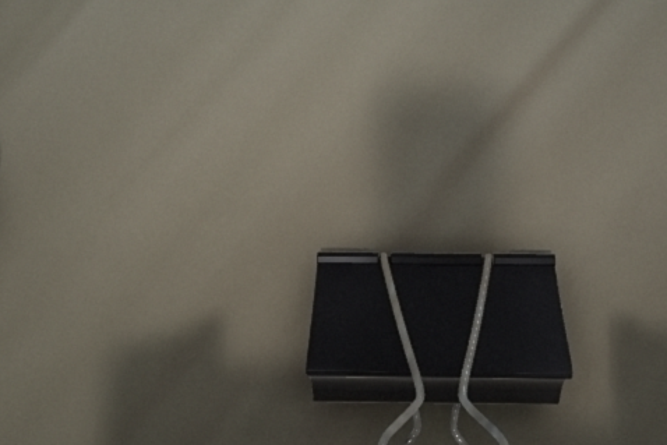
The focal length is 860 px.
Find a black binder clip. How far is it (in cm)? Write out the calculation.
Location: (405, 321)
Edge pixels: (311, 382), (563, 384)
Span in the image = √((563 − 311)² + (384 − 382)²) = 252 px
Actual span ≈ 5.0 cm
Depth = focal length × actual span ÷ span in the image = 860 × 5.0 ÷ 252 = 17.1 cm
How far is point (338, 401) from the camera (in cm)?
17.3
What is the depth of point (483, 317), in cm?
16.9
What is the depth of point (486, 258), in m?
0.178
